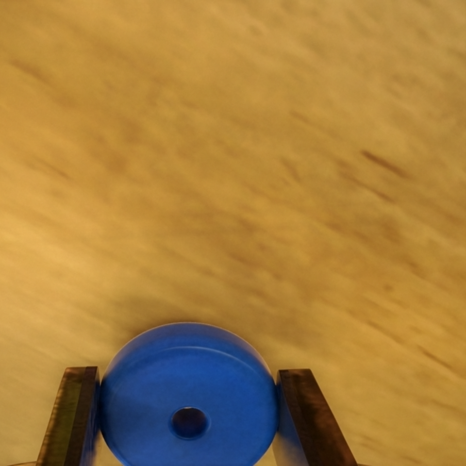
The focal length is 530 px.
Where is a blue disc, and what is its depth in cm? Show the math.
Location: (199, 432)
Endpoints: (99, 394), (278, 394)
Size in pixels = 278 - 99 = 179 px
Physical size ≈ 3.6 cm
Depth = focal length × physical size / size in pixels = 530 × 3.6 / 179 = 10.7 cm
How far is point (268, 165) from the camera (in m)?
0.12
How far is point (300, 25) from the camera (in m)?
0.11
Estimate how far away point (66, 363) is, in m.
0.13
